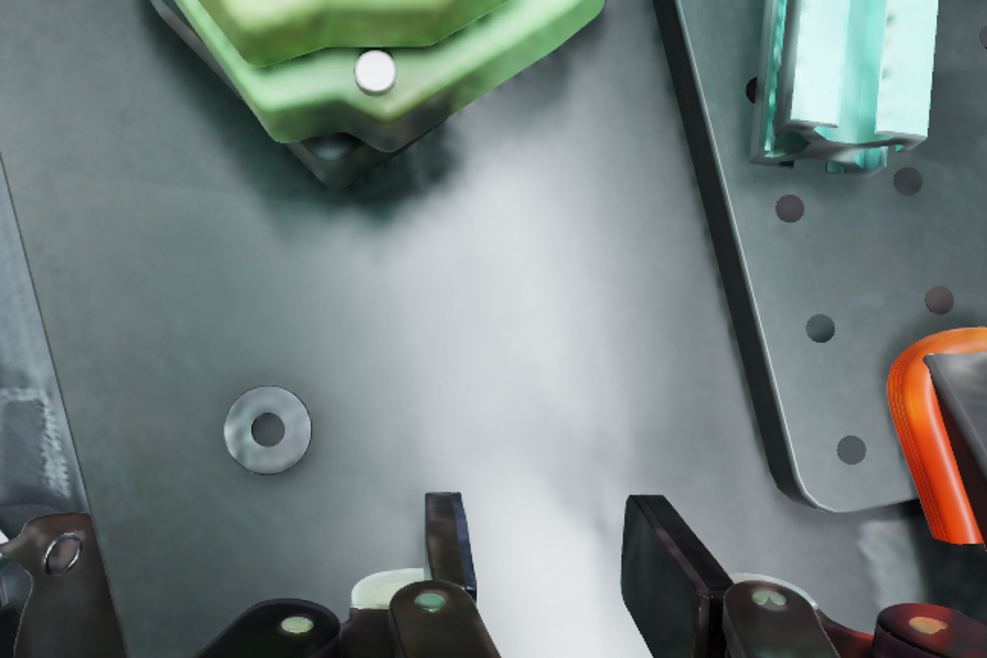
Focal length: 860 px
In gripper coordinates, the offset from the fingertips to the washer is 4.9 cm left, 1.1 cm up and 2.2 cm forward.
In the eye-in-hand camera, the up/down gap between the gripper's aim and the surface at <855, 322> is 3.8 cm up.
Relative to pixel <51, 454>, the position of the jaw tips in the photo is lower.
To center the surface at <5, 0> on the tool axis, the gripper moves 11.5 cm left and 10.5 cm up.
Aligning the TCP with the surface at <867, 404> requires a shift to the right.
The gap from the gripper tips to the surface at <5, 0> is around 16.4 cm.
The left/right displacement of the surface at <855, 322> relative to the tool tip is 6.7 cm right.
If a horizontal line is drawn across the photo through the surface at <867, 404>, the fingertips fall below it.
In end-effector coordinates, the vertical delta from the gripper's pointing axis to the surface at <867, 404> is 2.2 cm up.
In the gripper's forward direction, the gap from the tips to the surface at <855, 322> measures 1.9 cm.
